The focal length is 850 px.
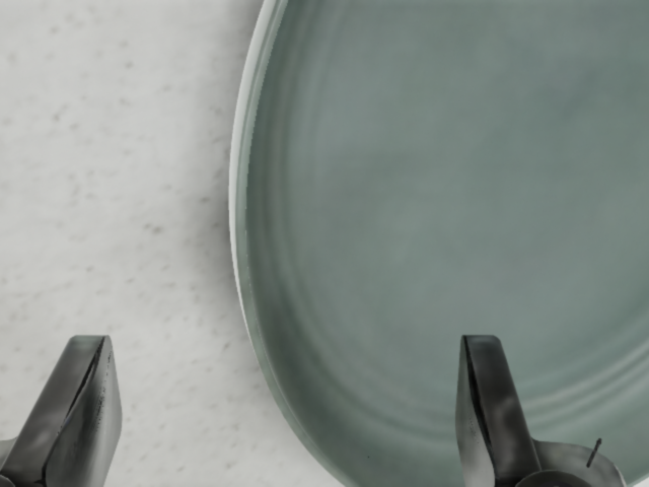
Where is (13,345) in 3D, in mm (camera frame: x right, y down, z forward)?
(-76, 25, 210)

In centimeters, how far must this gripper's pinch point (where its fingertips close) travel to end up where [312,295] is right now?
7.7

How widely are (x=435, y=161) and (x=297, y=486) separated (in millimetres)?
114

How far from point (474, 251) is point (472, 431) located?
0.433 ft

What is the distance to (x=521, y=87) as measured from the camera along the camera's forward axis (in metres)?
0.243

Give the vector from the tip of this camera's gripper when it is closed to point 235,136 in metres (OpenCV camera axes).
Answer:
(-0.012, -0.045, 0.021)

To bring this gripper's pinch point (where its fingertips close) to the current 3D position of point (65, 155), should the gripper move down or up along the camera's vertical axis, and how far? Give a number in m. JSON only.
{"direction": "up", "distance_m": 0.042}

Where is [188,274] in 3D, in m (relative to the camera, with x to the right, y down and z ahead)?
(-0.036, 0.008, 0.225)

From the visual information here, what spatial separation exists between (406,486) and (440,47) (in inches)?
5.10

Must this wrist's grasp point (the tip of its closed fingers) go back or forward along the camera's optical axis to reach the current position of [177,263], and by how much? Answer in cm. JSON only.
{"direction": "forward", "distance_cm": 6.2}

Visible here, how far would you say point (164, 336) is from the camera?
229 millimetres

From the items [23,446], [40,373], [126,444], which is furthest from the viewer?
[126,444]

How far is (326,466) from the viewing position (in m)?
0.222

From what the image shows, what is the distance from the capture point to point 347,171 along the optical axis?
9.01 inches

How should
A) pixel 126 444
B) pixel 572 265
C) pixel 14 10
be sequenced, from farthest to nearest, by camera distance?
pixel 572 265 → pixel 126 444 → pixel 14 10

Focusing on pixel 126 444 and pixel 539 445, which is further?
pixel 126 444

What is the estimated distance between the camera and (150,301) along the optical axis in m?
0.223

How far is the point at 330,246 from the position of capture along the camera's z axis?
236 mm

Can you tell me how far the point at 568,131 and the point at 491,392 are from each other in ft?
0.479

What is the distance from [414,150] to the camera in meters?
0.235

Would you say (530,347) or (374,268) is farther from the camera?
(530,347)

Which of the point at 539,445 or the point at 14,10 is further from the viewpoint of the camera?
the point at 14,10

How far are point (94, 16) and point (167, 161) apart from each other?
39 millimetres

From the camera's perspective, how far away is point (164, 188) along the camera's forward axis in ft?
0.697

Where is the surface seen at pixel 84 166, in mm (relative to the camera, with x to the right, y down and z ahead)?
(-57, -18, 201)

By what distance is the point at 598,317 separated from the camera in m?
0.301
